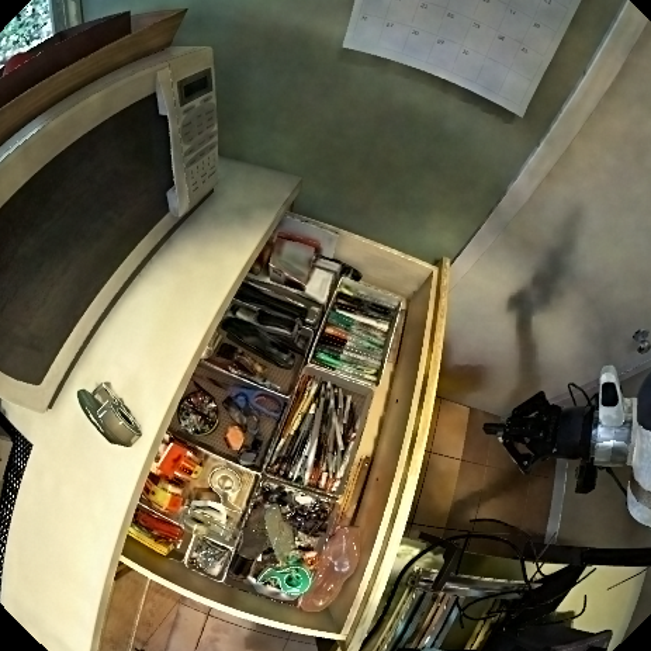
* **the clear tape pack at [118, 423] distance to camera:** 28 centimeters
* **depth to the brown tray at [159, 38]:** 24 centimeters
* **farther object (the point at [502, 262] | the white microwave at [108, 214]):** The point at [502, 262]
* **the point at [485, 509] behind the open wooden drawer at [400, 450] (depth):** 73 centimeters
